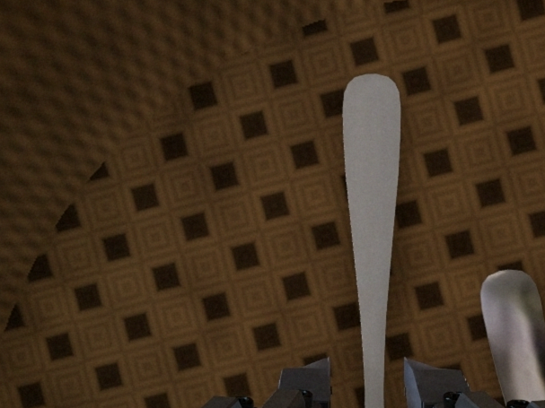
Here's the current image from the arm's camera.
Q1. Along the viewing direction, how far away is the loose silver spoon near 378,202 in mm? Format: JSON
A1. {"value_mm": 236}

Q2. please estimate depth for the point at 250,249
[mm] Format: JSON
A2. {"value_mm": 245}

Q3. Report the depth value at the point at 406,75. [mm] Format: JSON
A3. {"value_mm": 239}

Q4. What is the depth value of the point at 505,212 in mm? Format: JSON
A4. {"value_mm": 238}

